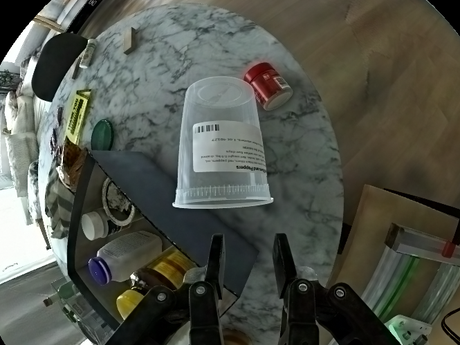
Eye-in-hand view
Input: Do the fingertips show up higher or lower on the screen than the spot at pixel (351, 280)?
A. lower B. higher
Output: B.
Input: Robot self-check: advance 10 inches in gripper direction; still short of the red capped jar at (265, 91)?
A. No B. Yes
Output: A.
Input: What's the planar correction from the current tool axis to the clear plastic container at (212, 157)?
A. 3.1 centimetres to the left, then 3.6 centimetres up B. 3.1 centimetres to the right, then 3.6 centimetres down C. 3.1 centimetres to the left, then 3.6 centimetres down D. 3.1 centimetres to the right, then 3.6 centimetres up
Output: A.
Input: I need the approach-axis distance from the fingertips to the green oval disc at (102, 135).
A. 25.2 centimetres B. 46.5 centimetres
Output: A.
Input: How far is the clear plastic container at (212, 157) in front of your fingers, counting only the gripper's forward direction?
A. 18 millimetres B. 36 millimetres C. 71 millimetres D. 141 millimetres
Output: C.
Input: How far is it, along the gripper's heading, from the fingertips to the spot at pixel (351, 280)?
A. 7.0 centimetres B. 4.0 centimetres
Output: A.
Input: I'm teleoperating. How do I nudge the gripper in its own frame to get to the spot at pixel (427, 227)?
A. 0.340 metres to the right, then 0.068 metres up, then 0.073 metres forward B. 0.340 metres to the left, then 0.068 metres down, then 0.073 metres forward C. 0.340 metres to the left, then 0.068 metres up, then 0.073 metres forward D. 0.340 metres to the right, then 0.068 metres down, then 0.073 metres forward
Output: D.
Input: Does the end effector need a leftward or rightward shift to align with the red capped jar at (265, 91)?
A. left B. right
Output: B.
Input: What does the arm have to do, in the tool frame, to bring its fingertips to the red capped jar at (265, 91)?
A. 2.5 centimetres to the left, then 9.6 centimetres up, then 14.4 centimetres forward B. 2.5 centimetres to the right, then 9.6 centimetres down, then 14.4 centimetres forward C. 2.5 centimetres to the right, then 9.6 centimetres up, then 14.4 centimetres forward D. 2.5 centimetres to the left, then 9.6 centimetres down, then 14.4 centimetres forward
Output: C.
